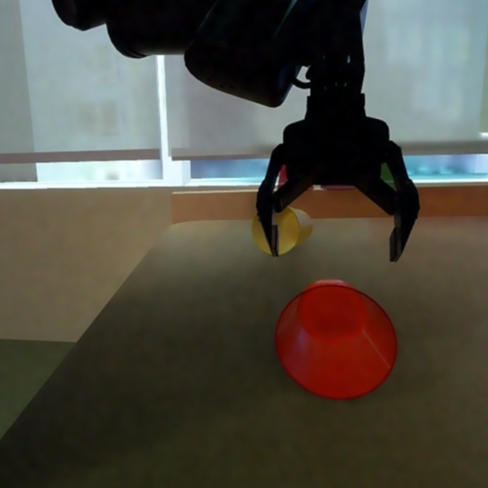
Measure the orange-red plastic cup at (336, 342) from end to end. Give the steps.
Real size ~ 8.3 cm
Edges: (292, 298), (379, 385)
Size in the image = sqrt((379 - 292)**2 + (385 - 298)**2) = 123 px
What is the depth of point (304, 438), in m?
0.253
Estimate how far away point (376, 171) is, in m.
0.383
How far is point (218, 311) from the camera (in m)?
0.441
